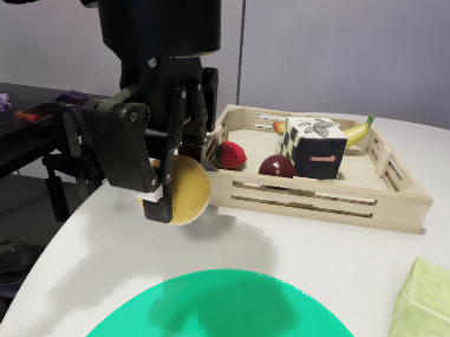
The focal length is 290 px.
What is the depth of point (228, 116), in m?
0.572
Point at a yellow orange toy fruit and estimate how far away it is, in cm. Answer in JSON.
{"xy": [186, 182], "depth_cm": 22.2}
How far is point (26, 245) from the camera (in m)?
0.285
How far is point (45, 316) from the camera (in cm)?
22.7
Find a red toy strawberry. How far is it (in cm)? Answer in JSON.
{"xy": [223, 159], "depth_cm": 43.3}
